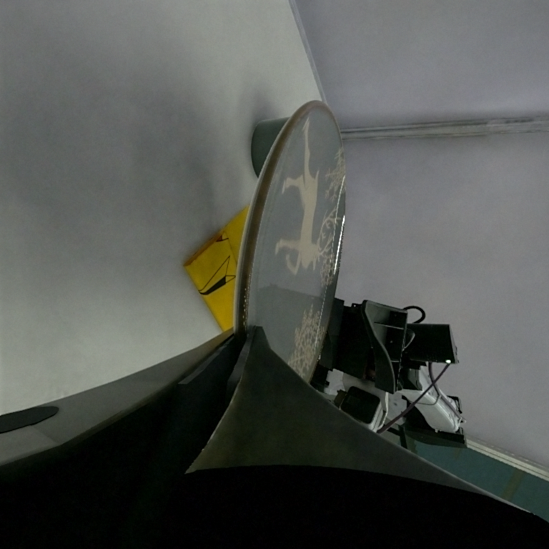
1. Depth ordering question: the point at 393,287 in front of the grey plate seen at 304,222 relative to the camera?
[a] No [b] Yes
a
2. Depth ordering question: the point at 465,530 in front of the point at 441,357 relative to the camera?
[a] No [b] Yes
b
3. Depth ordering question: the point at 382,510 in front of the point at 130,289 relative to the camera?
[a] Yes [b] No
a
